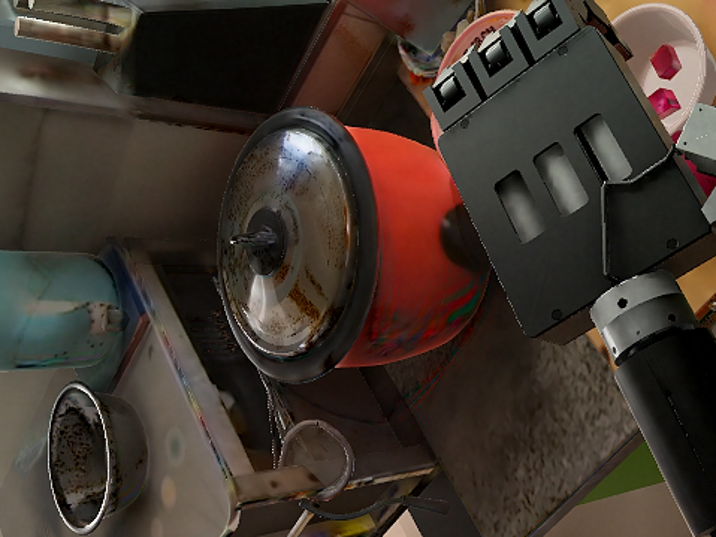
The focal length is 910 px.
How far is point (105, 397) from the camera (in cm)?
102.5
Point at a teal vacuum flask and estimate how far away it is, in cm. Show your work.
Pixel: (75, 320)
Opposite edges: (41, 251), (41, 369)
Size in the image = 369 − 251 = 118 px
Real size ≈ 13.3 cm
Distance from the camera = focal length × real size ÷ size in the image = 910 × 13.3 ÷ 118 = 102.6 cm
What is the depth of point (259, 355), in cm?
98.2
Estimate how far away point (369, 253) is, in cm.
85.0
